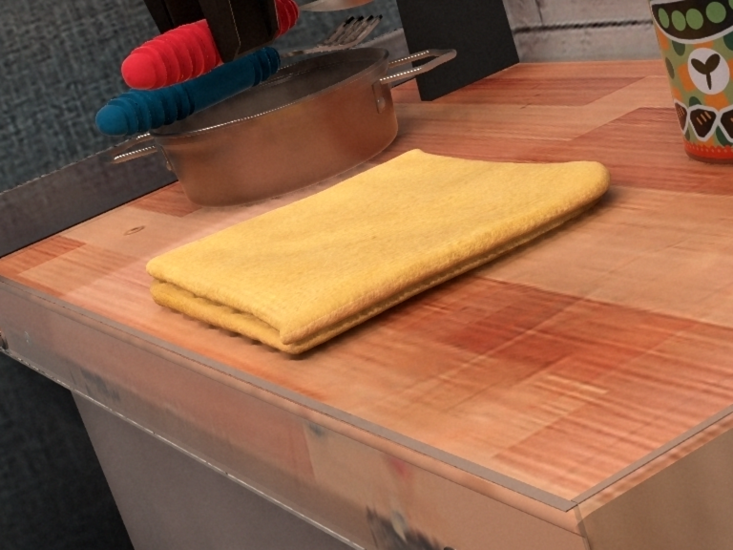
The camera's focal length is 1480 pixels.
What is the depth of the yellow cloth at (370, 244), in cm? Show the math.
Physical size ≈ 12.4 cm
Edge pixels: (194, 318), (572, 161)
Size in pixels = √((572 - 194)² + (318 - 161)²) = 409 px
Distance from the camera = focal length · physical size / size in pixels = 1480 · 12.4 / 409 = 44.9 cm
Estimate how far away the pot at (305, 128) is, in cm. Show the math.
Physical size ≈ 12.1 cm
Edge pixels: (179, 181), (456, 52)
Size in pixels = √((456 - 179)² + (181 - 52)²) = 306 px
Distance from the camera = focal length · physical size / size in pixels = 1480 · 12.1 / 306 = 58.5 cm
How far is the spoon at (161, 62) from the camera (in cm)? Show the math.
Physical size ≈ 3.6 cm
Edge pixels: (124, 78), (213, 41)
Size in pixels = √((213 - 124)² + (78 - 41)²) = 96 px
Distance from the camera = focal length · physical size / size in pixels = 1480 · 3.6 / 96 = 55.5 cm
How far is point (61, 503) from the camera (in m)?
0.665
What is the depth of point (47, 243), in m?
0.627
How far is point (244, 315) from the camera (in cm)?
41.4
